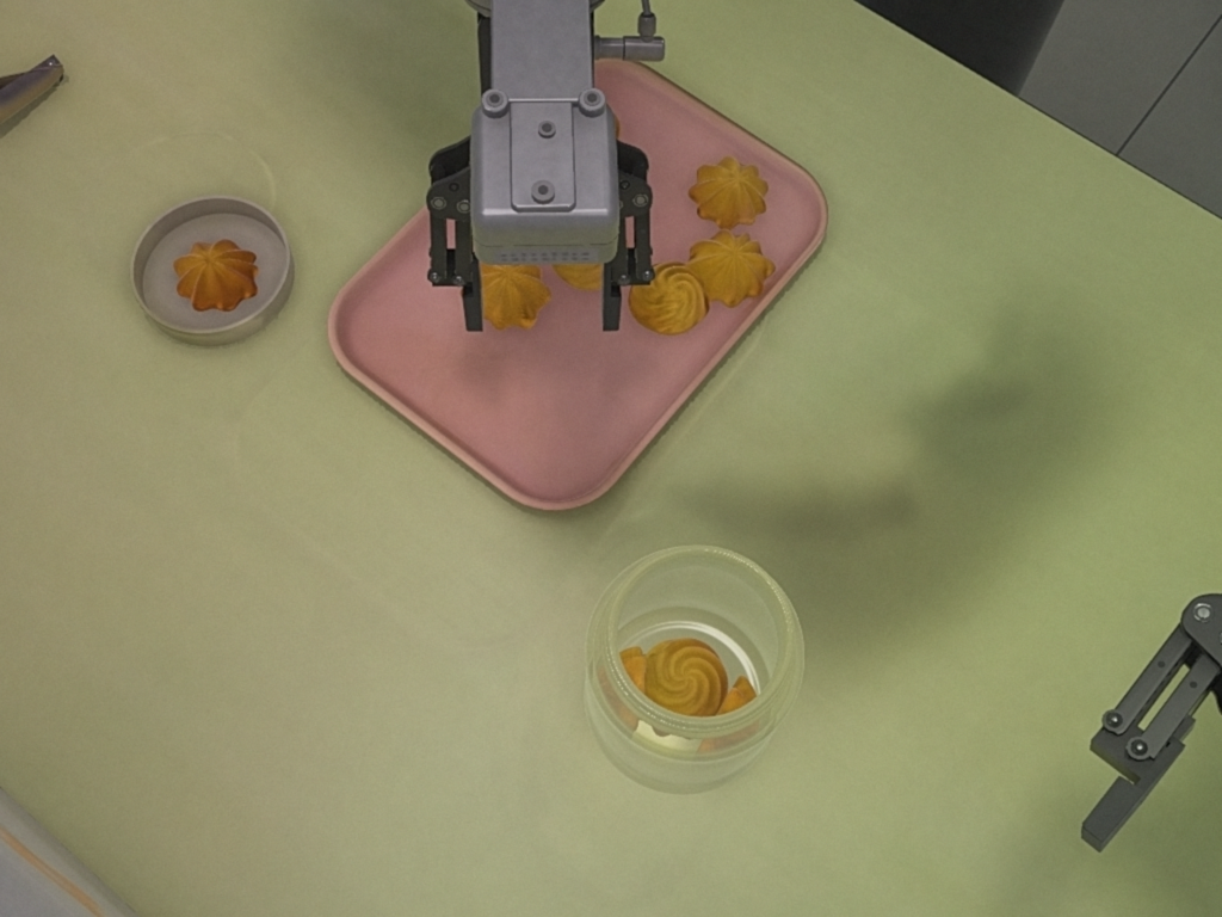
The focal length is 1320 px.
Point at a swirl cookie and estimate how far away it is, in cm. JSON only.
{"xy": [673, 288], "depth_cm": 66.3}
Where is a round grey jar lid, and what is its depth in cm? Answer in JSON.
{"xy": [257, 238], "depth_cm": 68.7}
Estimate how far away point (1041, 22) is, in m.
0.798
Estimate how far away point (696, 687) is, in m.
0.565
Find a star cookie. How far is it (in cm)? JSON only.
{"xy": [728, 283], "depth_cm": 67.0}
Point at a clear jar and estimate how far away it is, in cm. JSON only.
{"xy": [667, 761], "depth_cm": 51.0}
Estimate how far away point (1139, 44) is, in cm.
167.5
